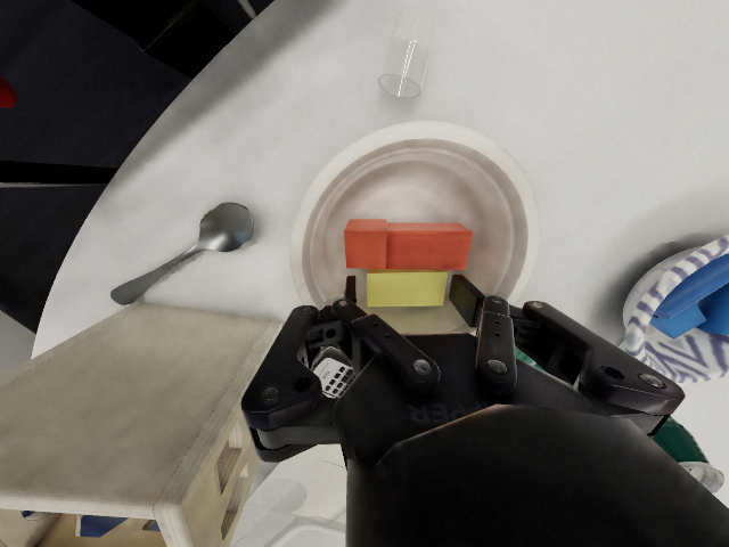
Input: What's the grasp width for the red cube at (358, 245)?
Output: 2.9 centimeters.
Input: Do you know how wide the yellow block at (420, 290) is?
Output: 3.1 centimeters.
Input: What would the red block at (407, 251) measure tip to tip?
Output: 5.9 centimeters.
